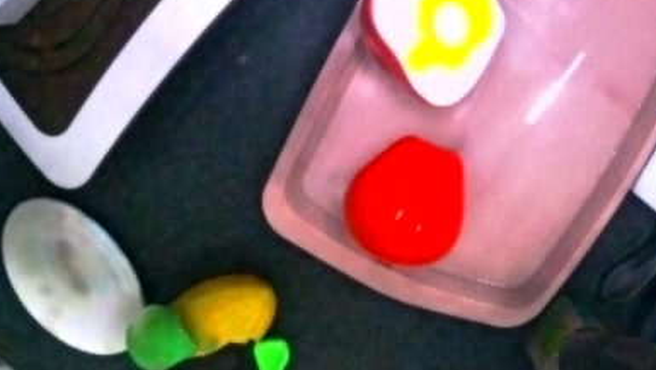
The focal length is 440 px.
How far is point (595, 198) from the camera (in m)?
0.191
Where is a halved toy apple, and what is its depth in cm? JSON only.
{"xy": [423, 38], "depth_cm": 14.5}
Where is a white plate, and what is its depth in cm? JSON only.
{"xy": [74, 248], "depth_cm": 18.6}
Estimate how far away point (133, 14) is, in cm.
13.4
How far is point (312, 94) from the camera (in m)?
0.165
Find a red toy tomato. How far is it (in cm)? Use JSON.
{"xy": [397, 229], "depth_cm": 16.0}
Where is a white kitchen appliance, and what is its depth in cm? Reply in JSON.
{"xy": [99, 60], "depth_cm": 13.7}
